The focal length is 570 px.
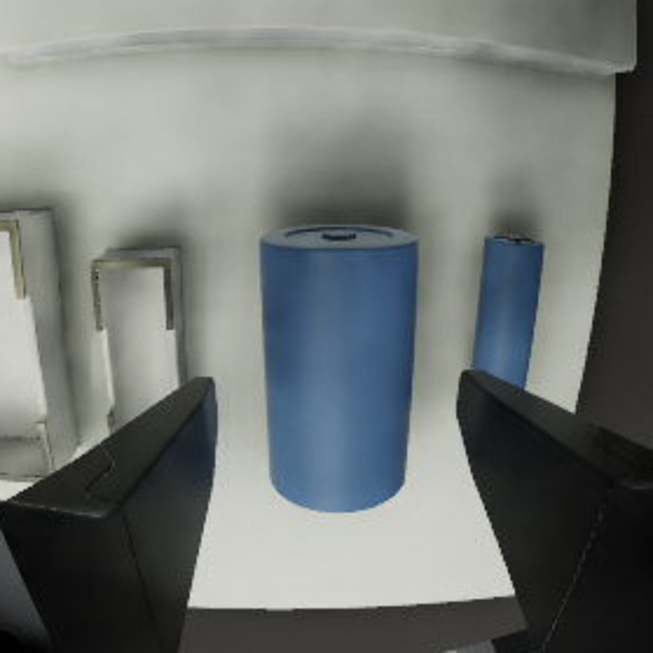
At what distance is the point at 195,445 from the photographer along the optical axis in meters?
0.088

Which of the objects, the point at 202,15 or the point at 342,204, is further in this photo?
the point at 342,204

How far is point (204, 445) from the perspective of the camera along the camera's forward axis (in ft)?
0.308

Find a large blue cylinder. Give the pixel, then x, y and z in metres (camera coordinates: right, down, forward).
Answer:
[310, 303], at (-0.003, -0.004, 0.105)

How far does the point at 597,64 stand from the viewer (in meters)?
0.112

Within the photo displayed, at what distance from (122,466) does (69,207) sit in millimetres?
83

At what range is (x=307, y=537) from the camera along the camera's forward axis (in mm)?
160

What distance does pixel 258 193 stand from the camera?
129 mm

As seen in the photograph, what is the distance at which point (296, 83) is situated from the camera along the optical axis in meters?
0.122

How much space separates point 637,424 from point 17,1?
0.209 m

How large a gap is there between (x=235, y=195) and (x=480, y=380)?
2.73 inches

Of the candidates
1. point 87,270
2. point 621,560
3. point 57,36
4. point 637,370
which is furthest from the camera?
point 637,370

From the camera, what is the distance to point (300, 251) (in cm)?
10.3

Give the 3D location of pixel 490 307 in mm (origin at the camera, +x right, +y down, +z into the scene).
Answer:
(39, -5, 130)

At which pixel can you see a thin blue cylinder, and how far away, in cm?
[504,307], 12.7 cm

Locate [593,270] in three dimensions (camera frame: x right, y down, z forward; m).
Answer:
(0.072, -0.016, 0.141)

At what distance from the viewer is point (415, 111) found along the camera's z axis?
12.6cm

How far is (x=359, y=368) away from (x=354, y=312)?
0.011 m
